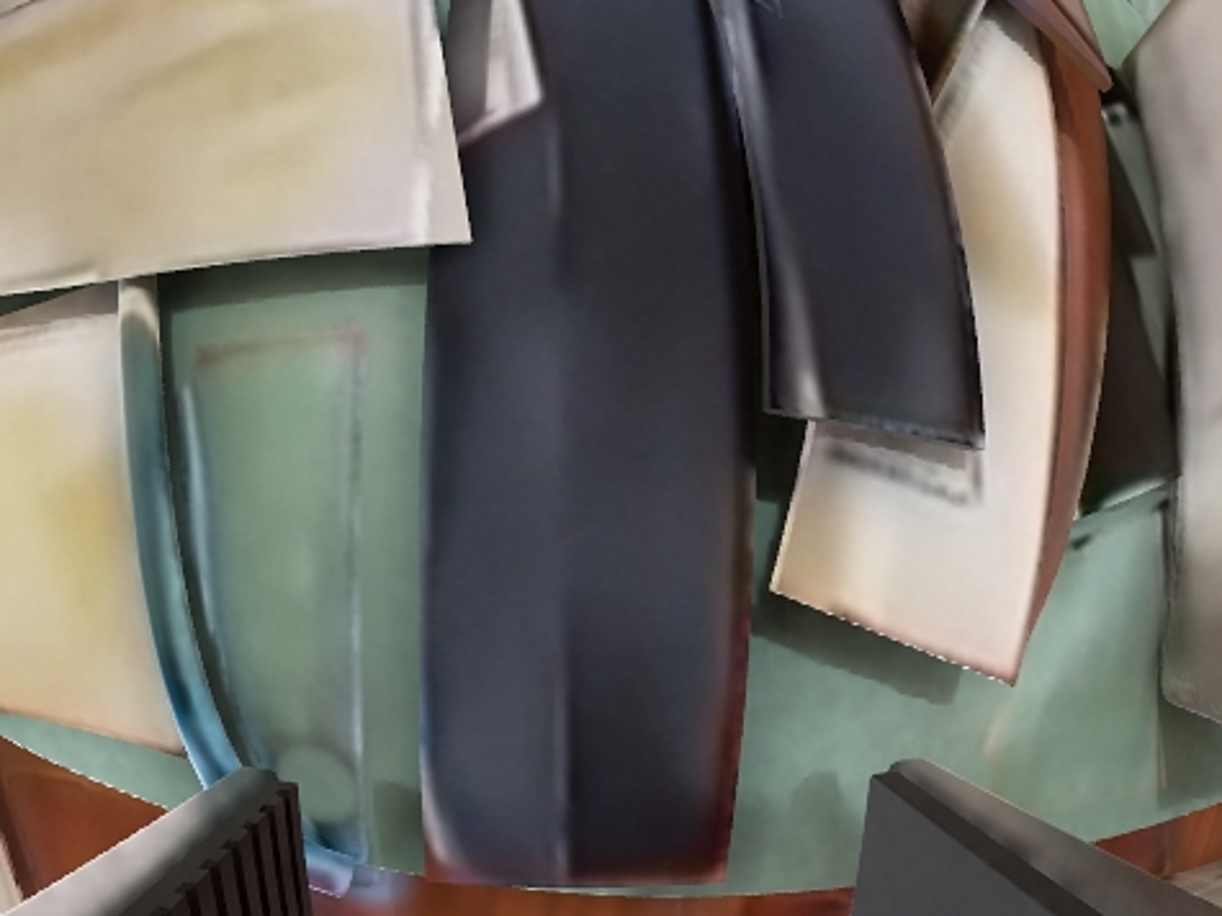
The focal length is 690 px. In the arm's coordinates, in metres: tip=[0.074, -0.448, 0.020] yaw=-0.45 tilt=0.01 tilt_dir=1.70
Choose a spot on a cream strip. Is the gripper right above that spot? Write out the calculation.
Cream strip: pixel (168, 165)
Spot straight below the gripper: (579, 777)
Offset right in the picture: about -0.072 m
Offset up in the picture: about 0.099 m
Picture right, in the arm's axes = (cos(yaw), sin(yaw)) = (cos(-0.45), sin(-0.45)) = (0.900, -0.435)
Picture up, in the arm's axes = (-sin(yaw), cos(yaw)) = (0.435, 0.900)
Move = offset right * picture right + offset up * picture up = -0.072 * (0.900, -0.435) + 0.099 * (0.435, 0.900) = (-0.022, 0.120) m
New position = tip + move = (0.074, -0.448) + (-0.022, 0.120) = (0.052, -0.328) m
Length of the move = sqrt((-0.022)^2 + 0.120^2) = 0.122 m
Lined up (within 0.02 m)? 0.122 >= 0.02, so no
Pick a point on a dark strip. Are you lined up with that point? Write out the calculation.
Dark strip: pixel (587, 232)
Spot straight below the gripper: (579, 777)
Offset right in the picture: about 0.001 m
Offset up in the picture: about 0.080 m
Picture right, in the arm's axes = (cos(yaw), sin(yaw)) = (cos(-0.45), sin(-0.45)) = (0.900, -0.435)
Picture up, in the arm's axes = (-sin(yaw), cos(yaw)) = (0.435, 0.900)
Move = offset right * picture right + offset up * picture up = 0.001 * (0.900, -0.435) + 0.080 * (0.435, 0.900) = (0.036, 0.072) m
New position = tip + move = (0.074, -0.448) + (0.036, 0.072) = (0.110, -0.376) m
Length of the move = sqrt(0.036^2 + 0.072^2) = 0.080 m
Lined up (within 0.02 m)? 0.080 >= 0.02, so no
